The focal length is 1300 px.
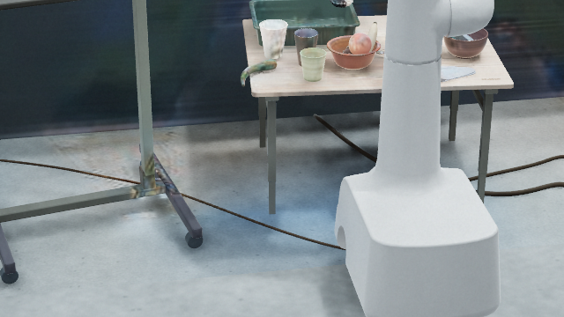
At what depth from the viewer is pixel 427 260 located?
3.387 m

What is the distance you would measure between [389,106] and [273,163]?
0.611 metres

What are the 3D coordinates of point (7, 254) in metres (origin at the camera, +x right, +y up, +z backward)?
(-0.791, -0.278, -3.753)

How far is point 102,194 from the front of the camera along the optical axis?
4081 mm

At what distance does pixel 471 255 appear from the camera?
3408 mm

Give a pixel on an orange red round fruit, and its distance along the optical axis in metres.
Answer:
[356, 47], 3.969 metres

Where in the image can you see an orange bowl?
(336, 49)

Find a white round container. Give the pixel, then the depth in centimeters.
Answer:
[275,49], 408.9 centimeters

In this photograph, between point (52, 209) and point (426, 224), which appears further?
point (52, 209)

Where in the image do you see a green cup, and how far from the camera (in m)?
[307,58], 3.908 m

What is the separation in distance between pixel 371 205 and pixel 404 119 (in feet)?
0.828

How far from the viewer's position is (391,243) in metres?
3.382

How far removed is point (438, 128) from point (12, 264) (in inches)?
49.84

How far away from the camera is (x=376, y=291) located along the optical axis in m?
3.439

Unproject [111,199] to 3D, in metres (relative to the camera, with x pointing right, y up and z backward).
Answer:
(-0.534, -0.128, -4.078)

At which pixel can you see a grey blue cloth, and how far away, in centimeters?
[456, 72], 399.5 centimeters

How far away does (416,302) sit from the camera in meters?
3.430

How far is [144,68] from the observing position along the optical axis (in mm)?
3929

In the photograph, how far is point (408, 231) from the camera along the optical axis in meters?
3.439

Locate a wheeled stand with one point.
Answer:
[147, 165]

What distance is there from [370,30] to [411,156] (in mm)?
619

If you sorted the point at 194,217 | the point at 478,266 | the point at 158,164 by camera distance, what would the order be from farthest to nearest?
the point at 158,164 → the point at 194,217 → the point at 478,266

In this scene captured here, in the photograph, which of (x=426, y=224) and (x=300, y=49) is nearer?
(x=426, y=224)
